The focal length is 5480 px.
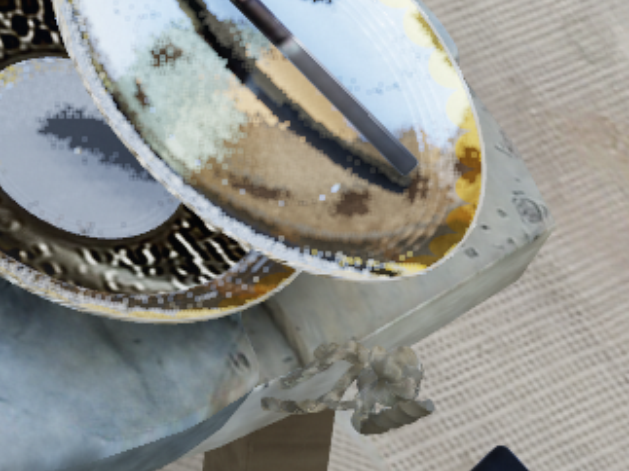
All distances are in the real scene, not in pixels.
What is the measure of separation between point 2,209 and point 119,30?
92mm

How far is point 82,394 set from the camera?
216.8 cm

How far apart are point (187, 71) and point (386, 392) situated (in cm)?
15.5

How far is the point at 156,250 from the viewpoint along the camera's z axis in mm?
2216

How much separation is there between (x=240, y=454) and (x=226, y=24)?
0.248 m

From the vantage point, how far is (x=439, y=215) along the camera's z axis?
2.194m

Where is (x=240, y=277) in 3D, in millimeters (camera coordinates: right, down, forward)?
(-30, 17, 2211)

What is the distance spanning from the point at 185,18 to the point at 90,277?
111mm

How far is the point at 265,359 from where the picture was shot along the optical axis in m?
2.229

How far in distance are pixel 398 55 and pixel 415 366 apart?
129 millimetres

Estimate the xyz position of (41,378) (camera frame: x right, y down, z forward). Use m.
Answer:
(-0.108, 0.057, 2.165)

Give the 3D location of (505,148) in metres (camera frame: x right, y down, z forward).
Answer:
(0.082, -0.037, 2.356)

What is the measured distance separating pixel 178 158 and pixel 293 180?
6.0cm

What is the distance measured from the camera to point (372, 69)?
2239 mm

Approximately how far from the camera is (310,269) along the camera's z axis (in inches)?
83.15

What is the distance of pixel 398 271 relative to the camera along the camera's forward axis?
2.149m

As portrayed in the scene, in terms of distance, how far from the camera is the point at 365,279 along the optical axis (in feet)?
6.982

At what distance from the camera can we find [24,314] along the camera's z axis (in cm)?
218.3
